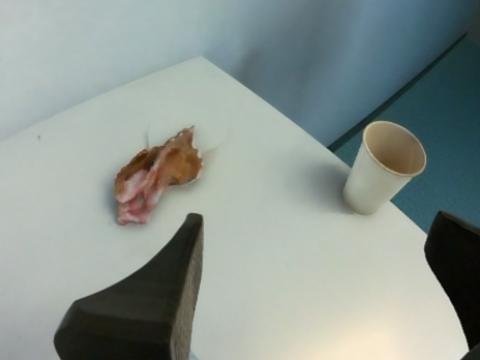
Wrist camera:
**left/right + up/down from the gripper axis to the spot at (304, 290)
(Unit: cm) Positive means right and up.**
(3.7, -14.1)

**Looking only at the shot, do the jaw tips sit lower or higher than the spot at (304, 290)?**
higher

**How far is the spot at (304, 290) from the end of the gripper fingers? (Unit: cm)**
18.2

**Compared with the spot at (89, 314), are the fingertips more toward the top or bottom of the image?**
top

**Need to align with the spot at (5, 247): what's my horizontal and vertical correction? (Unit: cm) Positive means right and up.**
(-26.4, -11.9)

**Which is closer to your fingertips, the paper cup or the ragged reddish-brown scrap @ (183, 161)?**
paper cup

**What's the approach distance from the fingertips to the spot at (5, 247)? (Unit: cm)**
11.3

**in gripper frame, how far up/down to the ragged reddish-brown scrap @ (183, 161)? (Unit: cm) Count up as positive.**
-5.7

